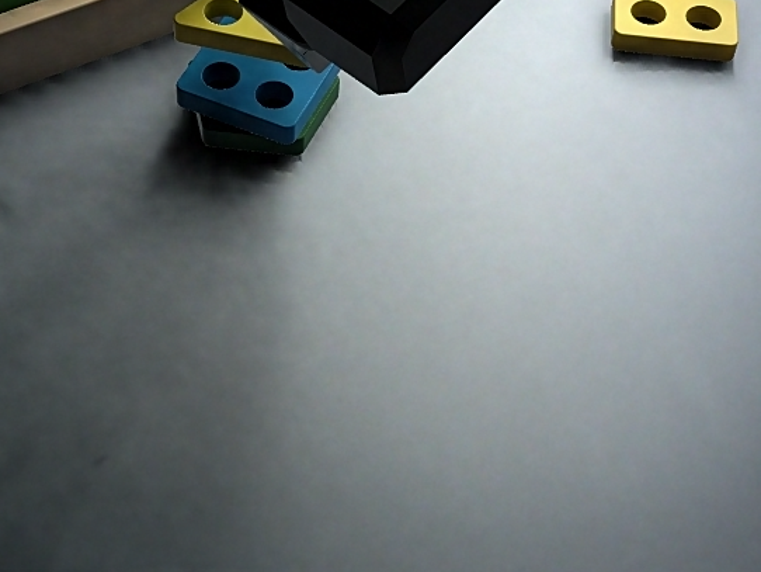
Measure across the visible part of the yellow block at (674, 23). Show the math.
Real span ≈ 4.5 cm
Edge pixels: (611, 17), (737, 30)
Span in pixels = √((737 − 611)² + (30 − 17)²) = 127 px
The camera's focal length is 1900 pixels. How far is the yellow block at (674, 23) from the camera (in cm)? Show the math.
Depth = focal length × real span / span in pixels = 1900 × 4.5 / 127 = 67.3 cm
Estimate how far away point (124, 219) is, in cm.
62.7
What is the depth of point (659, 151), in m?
0.658
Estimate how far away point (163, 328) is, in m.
0.599
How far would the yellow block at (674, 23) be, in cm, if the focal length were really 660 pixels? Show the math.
Depth = focal length × real span / span in pixels = 660 × 4.5 / 127 = 23.4 cm
